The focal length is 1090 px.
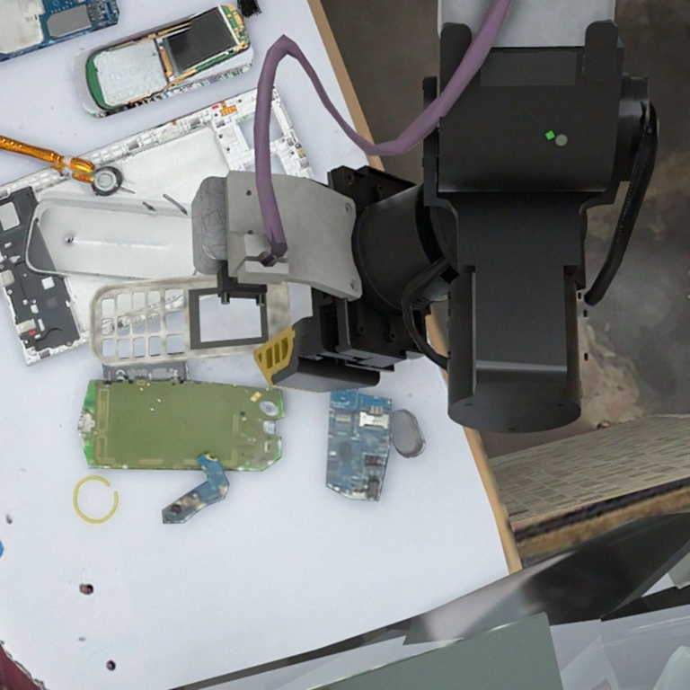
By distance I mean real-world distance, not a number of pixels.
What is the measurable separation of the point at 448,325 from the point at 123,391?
26.8 centimetres

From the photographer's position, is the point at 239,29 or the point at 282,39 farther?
the point at 239,29

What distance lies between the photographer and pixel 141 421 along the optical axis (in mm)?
667

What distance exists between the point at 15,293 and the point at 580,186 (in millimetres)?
402

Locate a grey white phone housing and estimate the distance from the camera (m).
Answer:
[83, 204], 0.706 m

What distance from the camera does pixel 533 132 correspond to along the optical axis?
0.408m

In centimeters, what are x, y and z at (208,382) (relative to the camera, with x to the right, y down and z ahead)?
(-8.3, 2.3, 67.1)

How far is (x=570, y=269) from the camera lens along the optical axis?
17.60 inches

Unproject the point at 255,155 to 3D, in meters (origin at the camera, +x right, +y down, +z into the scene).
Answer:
(-0.036, -0.077, 0.446)

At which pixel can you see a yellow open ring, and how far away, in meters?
[89,478], 0.665 meters

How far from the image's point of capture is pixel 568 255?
44.5 cm

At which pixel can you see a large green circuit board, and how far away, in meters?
[205, 419], 0.665 meters

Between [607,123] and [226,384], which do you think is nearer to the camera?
[607,123]

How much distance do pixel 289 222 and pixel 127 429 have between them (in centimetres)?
21.7

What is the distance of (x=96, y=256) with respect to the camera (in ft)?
2.292

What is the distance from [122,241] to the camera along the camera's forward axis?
0.700 meters

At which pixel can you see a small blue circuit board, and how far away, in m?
[177,511], 0.656 m

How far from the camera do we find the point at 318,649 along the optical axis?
2.163 ft

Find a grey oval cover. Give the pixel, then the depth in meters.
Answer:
(402, 429), 0.660 meters

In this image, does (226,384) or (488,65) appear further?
(226,384)

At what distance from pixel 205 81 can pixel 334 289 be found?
0.870 ft

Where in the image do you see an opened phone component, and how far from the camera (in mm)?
(141, 59), 726 mm

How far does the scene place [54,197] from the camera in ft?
2.313
